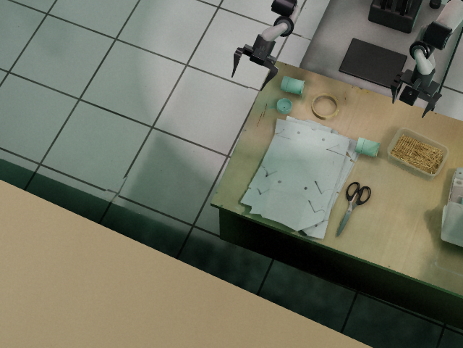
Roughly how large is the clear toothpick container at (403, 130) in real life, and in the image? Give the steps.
Real size ≈ 17.2 cm
Opposite edges: (391, 141), (442, 166)
Size in the image = sqrt((442 - 391)^2 + (166 - 141)^2) = 57 px
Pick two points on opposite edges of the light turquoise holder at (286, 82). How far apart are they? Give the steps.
Real size ≈ 7.1 cm
Opposite edges: (281, 82), (303, 88)
Size in the image = sqrt((303 - 281)^2 + (88 - 82)^2) = 23 px
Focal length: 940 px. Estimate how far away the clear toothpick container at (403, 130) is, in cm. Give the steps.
Depth = focal length * real size / size in the image = 940 * 17.2 / 57 = 283.6 cm
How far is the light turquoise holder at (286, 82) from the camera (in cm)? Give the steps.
Depth = focal length * real size / size in the image = 940 * 7.1 / 23 = 290.2 cm
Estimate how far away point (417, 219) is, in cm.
282.7
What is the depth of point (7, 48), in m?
3.475
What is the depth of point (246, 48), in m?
2.679
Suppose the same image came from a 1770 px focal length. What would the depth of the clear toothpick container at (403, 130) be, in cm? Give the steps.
Depth = focal length * real size / size in the image = 1770 * 17.2 / 57 = 534.1 cm
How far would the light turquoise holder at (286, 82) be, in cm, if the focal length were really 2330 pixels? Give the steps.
Depth = focal length * real size / size in the image = 2330 * 7.1 / 23 = 719.3 cm
